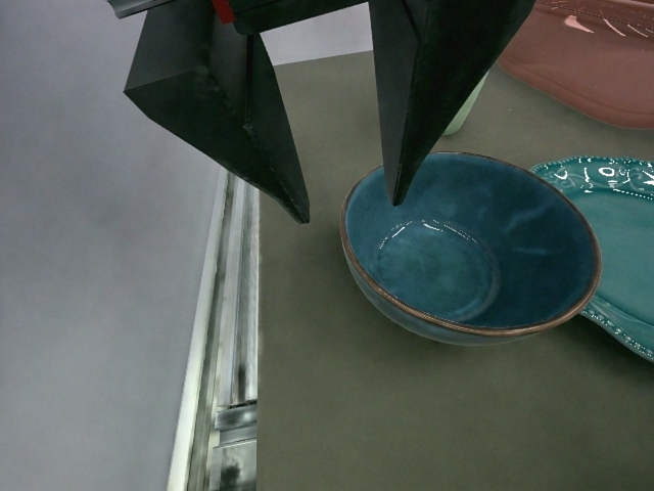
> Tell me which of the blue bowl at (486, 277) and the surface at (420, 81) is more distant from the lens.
The blue bowl at (486, 277)
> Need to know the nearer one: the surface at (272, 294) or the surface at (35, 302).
The surface at (35, 302)
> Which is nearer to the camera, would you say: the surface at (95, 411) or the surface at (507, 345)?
The surface at (95, 411)
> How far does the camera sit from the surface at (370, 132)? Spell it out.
Thirty-five centimetres
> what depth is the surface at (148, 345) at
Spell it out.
Eighteen centimetres
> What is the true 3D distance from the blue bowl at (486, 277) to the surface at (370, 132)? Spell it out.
Twenty-five centimetres
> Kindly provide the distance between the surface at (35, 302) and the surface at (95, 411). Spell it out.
Seven centimetres
